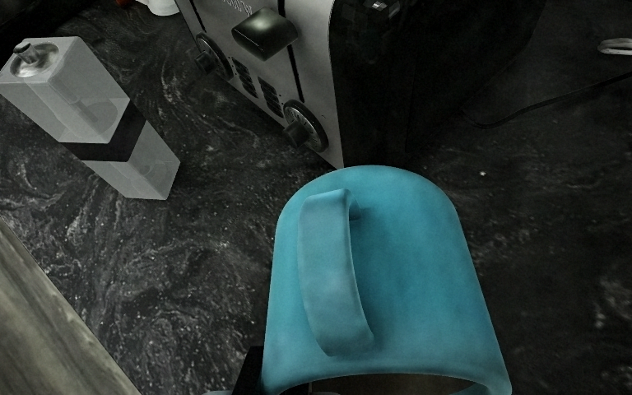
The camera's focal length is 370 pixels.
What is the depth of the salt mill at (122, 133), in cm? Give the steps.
Actual size ≈ 14.8 cm
Edge pixels: (35, 61), (175, 177)
Size in the image = sqrt((175 - 35)^2 + (177 - 61)^2) = 182 px
Depth = focal length * actual size / size in the image = 370 * 14.8 / 182 = 30.1 cm
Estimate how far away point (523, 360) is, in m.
0.253
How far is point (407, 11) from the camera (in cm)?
19.0
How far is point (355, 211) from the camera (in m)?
0.126
